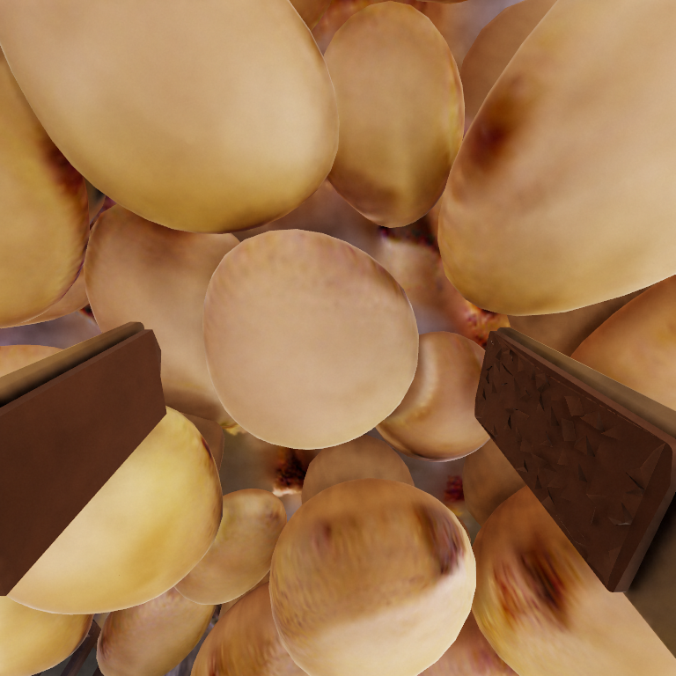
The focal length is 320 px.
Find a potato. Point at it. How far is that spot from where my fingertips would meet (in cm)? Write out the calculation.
Where the fingertips would meet: pixel (322, 373), depth ≈ 8.6 cm
Potato: pixel (300, 371), depth ≈ 7.5 cm
Forward = object depth - fingertip depth = 7.5 - 8.6 = -1.1 cm
Right of the fingertips ≈ -0.5 cm
Down from the fingertips ≈ -0.2 cm
Distance = √(forward² + right² + down²) = √((-1.1)² + (-0.5)² + (-0.2)²) = 1.2 cm
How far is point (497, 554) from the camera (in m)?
0.12
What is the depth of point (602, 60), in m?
0.04
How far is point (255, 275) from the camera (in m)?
0.07
